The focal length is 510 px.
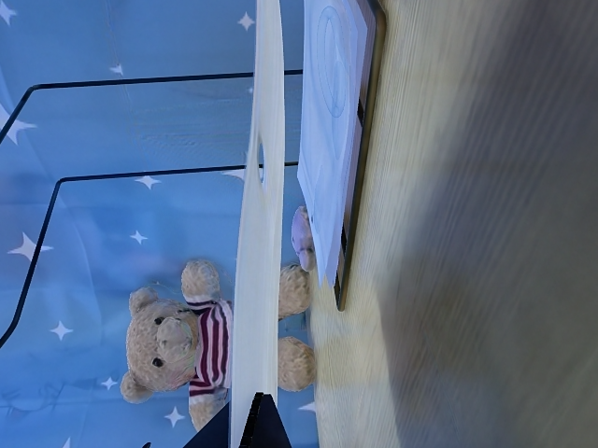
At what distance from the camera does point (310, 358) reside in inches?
28.44

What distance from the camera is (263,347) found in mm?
85

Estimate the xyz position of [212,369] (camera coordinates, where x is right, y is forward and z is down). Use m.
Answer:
(-0.127, 0.752, 0.213)

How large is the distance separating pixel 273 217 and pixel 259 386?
1.41 inches

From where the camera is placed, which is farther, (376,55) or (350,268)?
(350,268)

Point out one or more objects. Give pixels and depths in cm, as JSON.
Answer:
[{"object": "black wire storage rack", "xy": [369, 108], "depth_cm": 30.7}, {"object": "white rectangular packet", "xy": [252, 251], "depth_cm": 7.3}, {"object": "brown teddy bear", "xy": [156, 358], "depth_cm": 72.4}]

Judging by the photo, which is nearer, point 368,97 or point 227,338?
point 368,97

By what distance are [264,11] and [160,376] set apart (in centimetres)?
71.0

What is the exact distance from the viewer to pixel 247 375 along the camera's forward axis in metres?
0.064

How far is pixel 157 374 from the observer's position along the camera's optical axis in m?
0.729

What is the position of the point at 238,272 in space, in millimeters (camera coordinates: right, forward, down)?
(-7, 62, 6)

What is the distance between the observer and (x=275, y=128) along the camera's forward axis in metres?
0.104

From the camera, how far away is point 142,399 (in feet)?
2.470

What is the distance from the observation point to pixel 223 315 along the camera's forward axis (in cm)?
76.7

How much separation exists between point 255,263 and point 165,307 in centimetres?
72.1

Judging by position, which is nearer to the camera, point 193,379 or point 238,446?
point 238,446

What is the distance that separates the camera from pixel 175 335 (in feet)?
2.382

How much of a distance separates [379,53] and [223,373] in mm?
587
